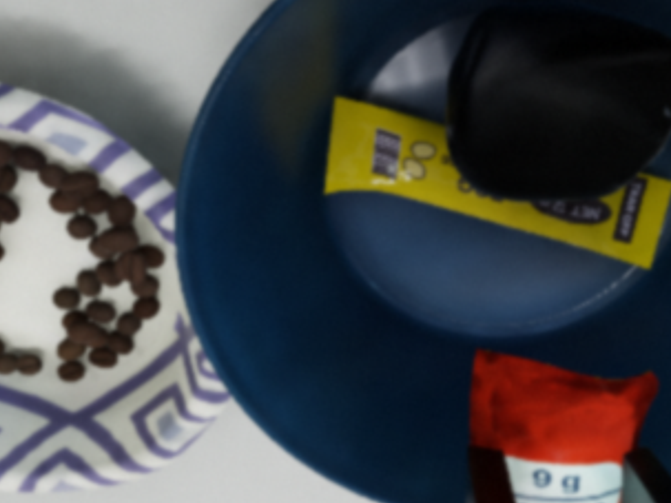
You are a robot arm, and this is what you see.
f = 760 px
[INFO] sideways move to the coffee bean at (118,238): 12.6 cm to the left.
[INFO] the coffee bean at (118,238) offset from the fingertips along pointing direction: 8.6 cm.
[INFO] wrist image vertical delta from the tool axis to the coffee bean at (118,238): 4.4 cm up.
